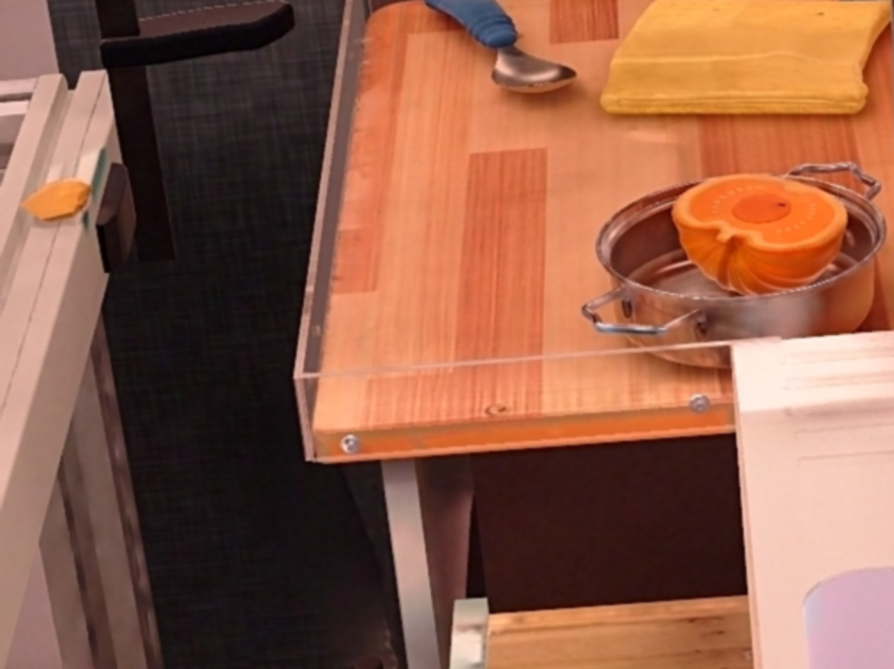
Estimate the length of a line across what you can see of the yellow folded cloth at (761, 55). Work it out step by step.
True size ≈ 10.3 cm
Opposite edges: (613, 55), (867, 55)
Size in the image = 867 - 613 = 254 px
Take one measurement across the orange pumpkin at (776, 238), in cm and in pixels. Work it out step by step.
True size ≈ 5.9 cm
Opposite edges: (672, 218), (838, 251)
Size in the image = √((838 - 672)² + (251 - 218)²) = 169 px
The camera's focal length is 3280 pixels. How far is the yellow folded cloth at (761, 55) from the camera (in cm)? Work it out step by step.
Distance from the camera = focal length × true size / size in the image = 3280 × 10.3 / 254 = 133.0 cm
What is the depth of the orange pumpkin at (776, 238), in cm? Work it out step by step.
Distance from the camera = focal length × true size / size in the image = 3280 × 5.9 / 169 = 114.5 cm
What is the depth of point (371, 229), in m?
1.223
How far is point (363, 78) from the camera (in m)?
1.353
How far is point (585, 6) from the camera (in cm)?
140.2
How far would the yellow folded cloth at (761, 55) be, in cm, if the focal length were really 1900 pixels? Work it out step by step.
Distance from the camera = focal length × true size / size in the image = 1900 × 10.3 / 254 = 77.0 cm
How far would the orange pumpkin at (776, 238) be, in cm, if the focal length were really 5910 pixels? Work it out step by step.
Distance from the camera = focal length × true size / size in the image = 5910 × 5.9 / 169 = 206.3 cm
